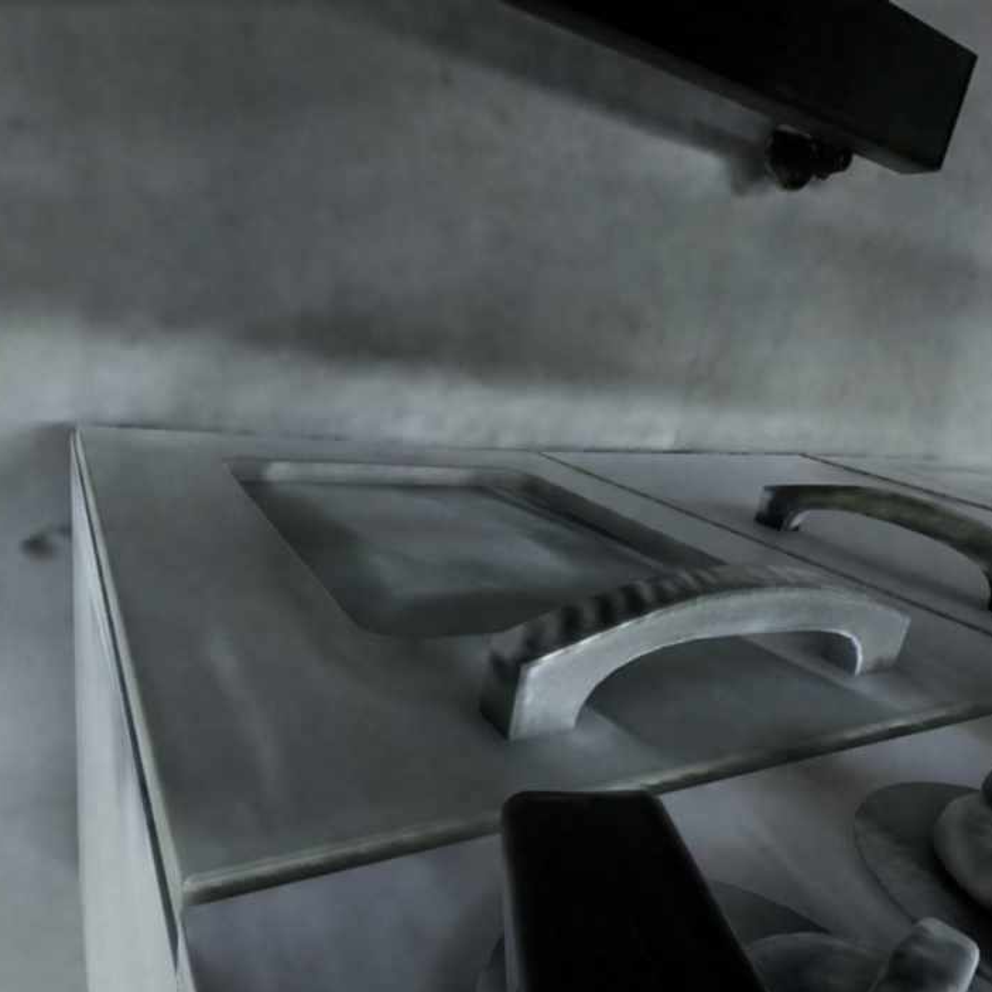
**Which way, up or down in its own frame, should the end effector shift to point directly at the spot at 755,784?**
down

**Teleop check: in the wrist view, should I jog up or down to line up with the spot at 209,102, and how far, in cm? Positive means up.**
+20.0

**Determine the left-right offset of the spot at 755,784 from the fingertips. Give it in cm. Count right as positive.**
+4.6

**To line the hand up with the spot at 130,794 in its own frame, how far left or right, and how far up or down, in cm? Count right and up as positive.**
(-7.7, -3.2)

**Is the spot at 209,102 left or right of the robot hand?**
left

